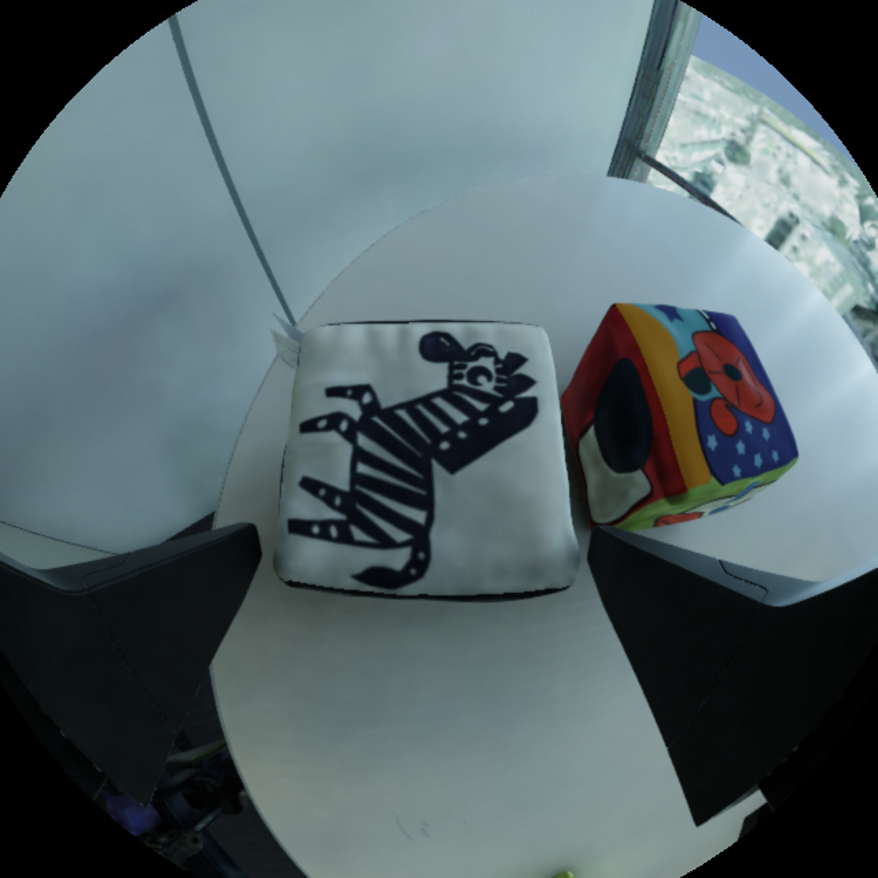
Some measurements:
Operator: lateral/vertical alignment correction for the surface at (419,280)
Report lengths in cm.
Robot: left 0.9, up 10.6
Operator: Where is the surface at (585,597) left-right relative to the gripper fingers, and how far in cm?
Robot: right 7.4
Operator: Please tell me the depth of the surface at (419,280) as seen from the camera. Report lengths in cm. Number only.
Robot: 21.8
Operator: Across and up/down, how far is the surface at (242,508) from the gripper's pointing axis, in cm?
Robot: left 9.9, down 2.4
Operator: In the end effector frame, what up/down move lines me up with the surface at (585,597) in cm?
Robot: down 5.9
